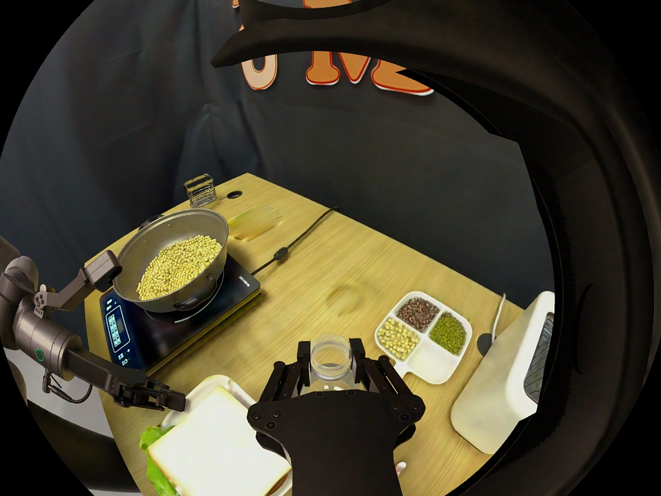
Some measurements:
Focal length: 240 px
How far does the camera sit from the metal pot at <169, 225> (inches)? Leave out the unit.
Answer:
19.1
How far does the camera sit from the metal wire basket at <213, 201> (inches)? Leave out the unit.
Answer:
29.2
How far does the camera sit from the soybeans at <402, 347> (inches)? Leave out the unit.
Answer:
14.7
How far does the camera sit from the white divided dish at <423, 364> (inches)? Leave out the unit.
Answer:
14.0
